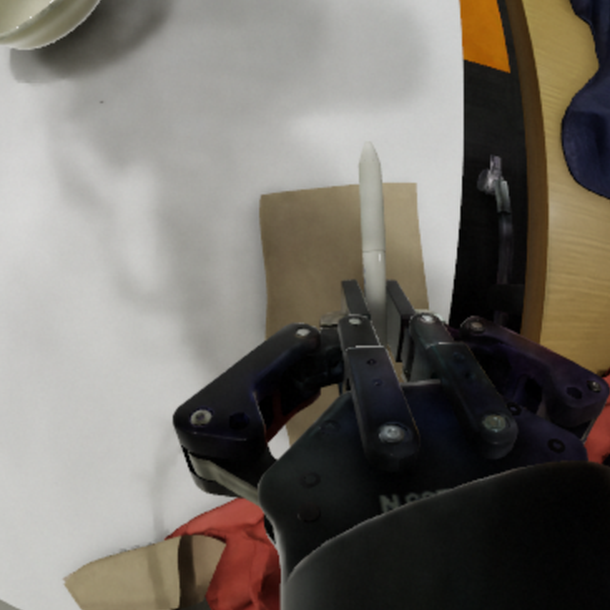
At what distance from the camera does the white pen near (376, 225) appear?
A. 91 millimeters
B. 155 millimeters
B. 155 millimeters
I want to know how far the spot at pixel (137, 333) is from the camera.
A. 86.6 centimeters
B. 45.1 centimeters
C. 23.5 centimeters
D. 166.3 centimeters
C. 23.5 centimeters
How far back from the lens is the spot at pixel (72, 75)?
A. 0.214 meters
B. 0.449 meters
A. 0.214 meters
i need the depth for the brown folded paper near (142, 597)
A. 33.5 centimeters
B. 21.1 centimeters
B. 21.1 centimeters
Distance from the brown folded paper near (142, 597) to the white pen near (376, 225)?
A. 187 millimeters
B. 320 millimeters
B. 320 millimeters
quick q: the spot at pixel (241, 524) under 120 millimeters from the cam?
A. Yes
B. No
B. No
